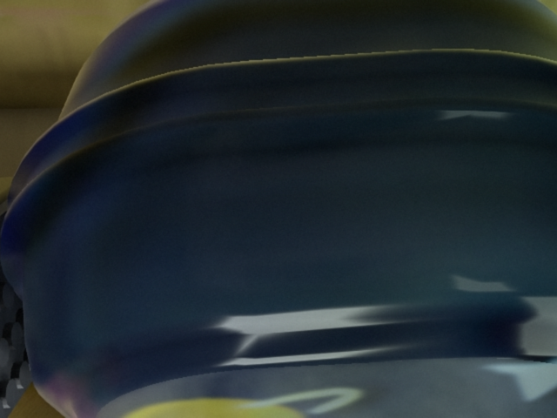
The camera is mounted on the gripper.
<question>How far back from the lens is point <384, 220>?</question>
<answer>5.7 cm</answer>
<question>I'd like to know the distance between point <247, 100> and point <348, 39>.</question>
<answer>1.3 cm</answer>
<question>How far is point <135, 229> from me, looking through this camera?</question>
<answer>6.0 cm</answer>
<question>Find out if point <355, 68> is farther than 10 cm from the camera
True or false?</question>
<answer>false</answer>
<question>How far back from the lens is point <247, 100>?</question>
<answer>6.1 cm</answer>
